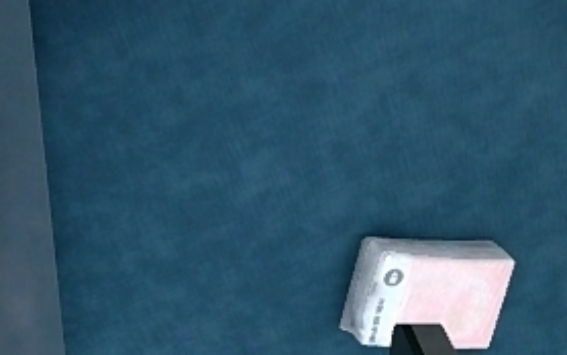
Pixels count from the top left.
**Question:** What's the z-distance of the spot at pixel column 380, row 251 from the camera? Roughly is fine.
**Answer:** 0.38 m

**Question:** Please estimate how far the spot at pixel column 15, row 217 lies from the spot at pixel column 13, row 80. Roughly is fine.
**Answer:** 0.04 m

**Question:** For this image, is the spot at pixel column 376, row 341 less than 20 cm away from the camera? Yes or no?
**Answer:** no

